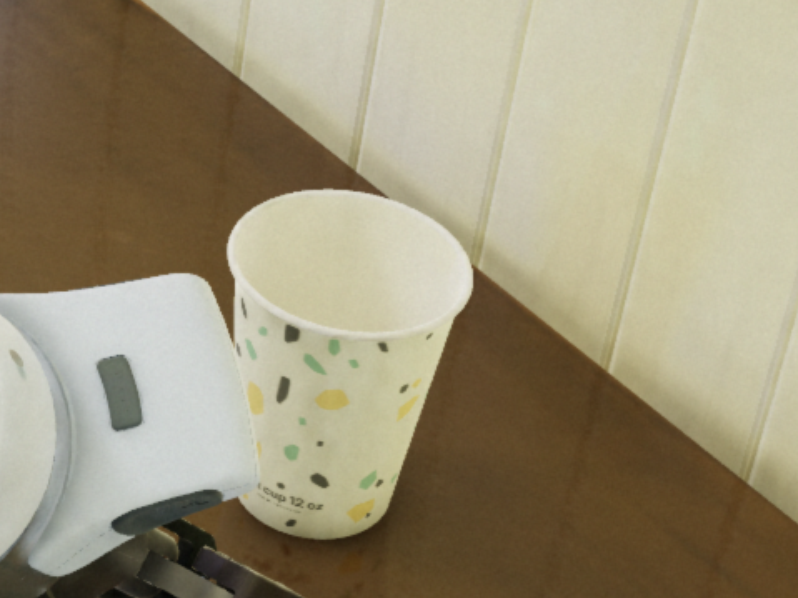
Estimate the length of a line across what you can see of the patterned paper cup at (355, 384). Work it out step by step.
Physical size ≈ 12.7 cm
Endpoints: (346, 190), (362, 531)
Size in pixels = √((362 − 346)² + (531 − 190)²) = 341 px
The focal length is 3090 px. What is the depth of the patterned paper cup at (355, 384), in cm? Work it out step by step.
Depth = focal length × physical size ÷ size in pixels = 3090 × 12.7 ÷ 341 = 115.1 cm
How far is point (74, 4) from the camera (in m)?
1.408
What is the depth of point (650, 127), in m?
1.226
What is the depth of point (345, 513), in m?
1.147
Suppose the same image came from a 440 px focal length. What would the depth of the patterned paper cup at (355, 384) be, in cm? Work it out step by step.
Depth = focal length × physical size ÷ size in pixels = 440 × 12.7 ÷ 341 = 16.4 cm
